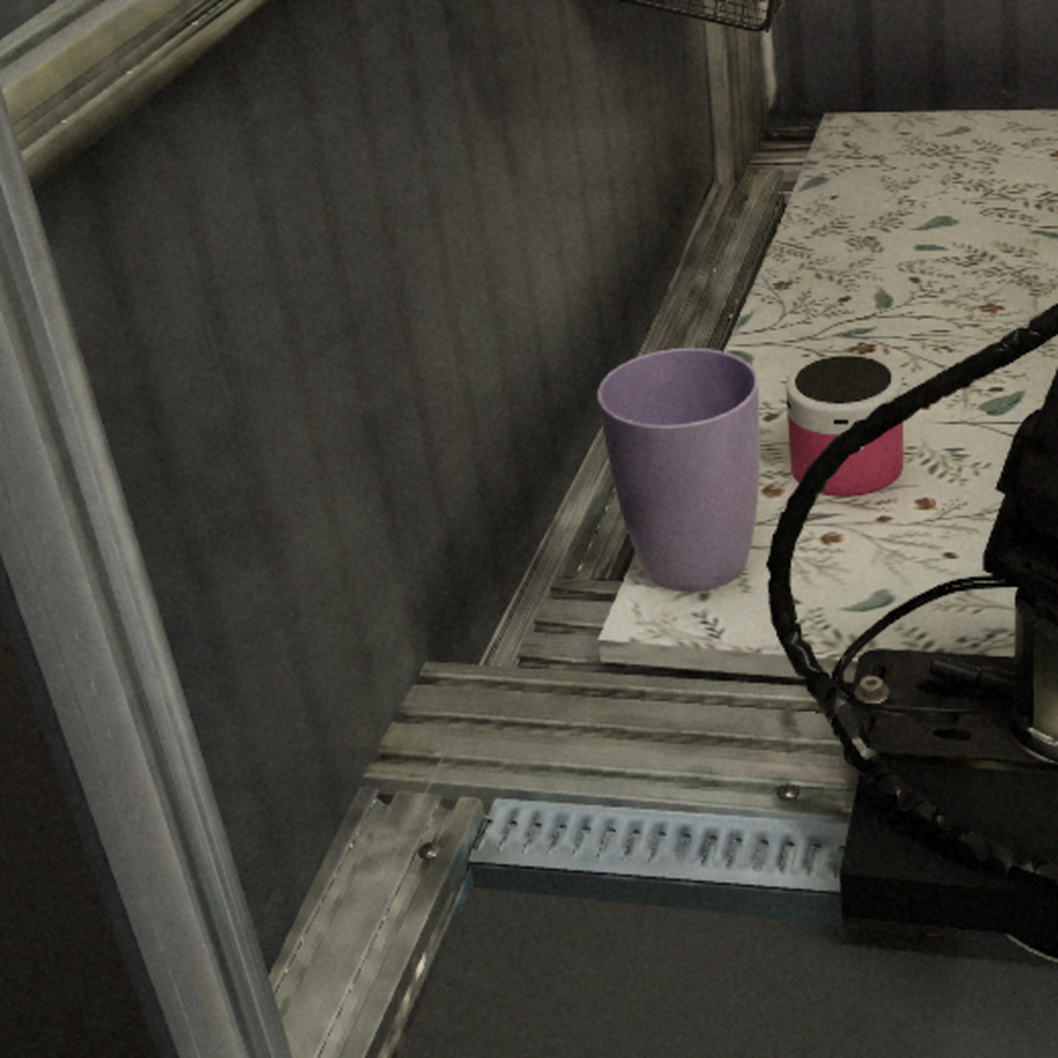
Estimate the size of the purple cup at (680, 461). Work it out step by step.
Real size ≈ 12.1 cm
Edge pixels: (676, 348), (685, 590)
Size in pixels = √((685 − 676)² + (590 − 348)²) = 242 px
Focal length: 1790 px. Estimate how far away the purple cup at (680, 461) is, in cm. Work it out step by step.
Distance from the camera = focal length × real size ÷ size in pixels = 1790 × 12.1 ÷ 242 = 89.5 cm
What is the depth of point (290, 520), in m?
0.733
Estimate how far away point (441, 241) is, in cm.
88.5
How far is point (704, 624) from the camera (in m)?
0.877
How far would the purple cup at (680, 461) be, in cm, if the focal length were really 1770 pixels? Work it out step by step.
Distance from the camera = focal length × real size ÷ size in pixels = 1770 × 12.1 ÷ 242 = 88.5 cm
